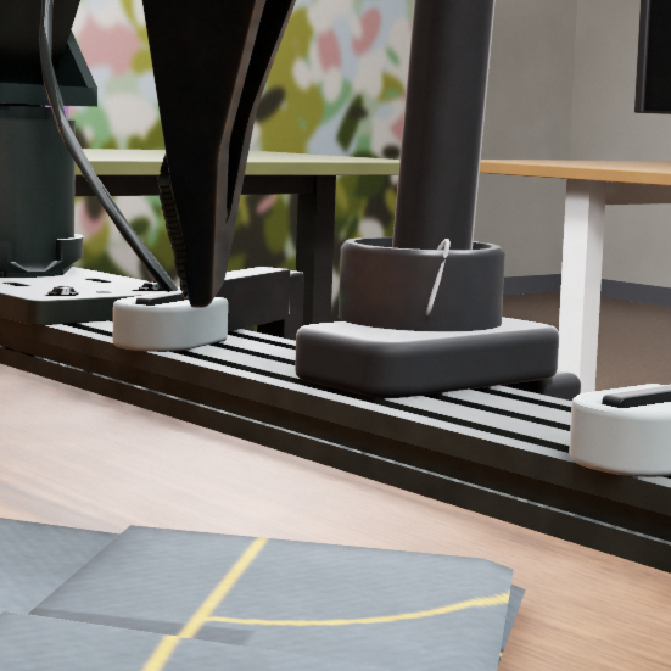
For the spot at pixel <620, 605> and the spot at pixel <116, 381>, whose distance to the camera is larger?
The spot at pixel <116, 381>.
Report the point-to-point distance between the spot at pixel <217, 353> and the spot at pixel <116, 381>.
Roughly 3.9 cm.
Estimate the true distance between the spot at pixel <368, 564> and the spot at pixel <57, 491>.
Roughly 11.5 cm.
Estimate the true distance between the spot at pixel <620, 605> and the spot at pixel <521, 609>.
Roughly 2.1 cm.
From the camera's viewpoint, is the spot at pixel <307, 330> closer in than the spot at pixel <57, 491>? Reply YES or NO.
NO.
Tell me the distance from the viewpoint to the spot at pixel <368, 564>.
Roughly 30.4 cm.
